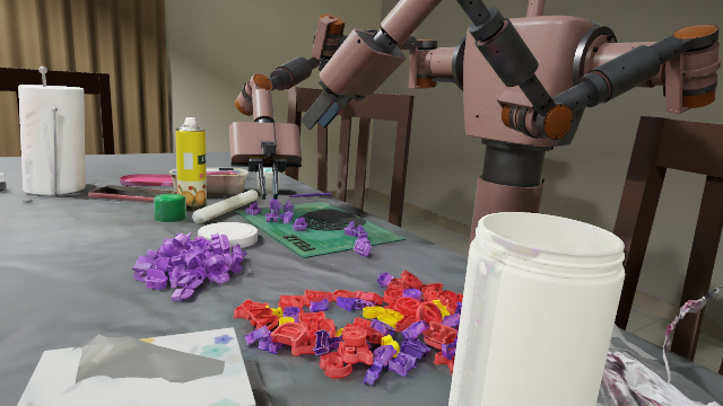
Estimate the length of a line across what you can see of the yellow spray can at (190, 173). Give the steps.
Real size ≈ 19.2 cm
Edges: (189, 117), (192, 210)
Apparent size = √((192 - 189)² + (210 - 117)²) = 93 px
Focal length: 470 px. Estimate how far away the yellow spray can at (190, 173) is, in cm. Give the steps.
Distance = focal length × real size / apparent size = 470 × 19.2 / 93 = 97.0 cm
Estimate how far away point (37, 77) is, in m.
1.476
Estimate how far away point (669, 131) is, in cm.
68.3
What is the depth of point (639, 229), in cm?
72.5
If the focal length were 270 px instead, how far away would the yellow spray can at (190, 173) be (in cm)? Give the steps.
Distance = focal length × real size / apparent size = 270 × 19.2 / 93 = 55.7 cm
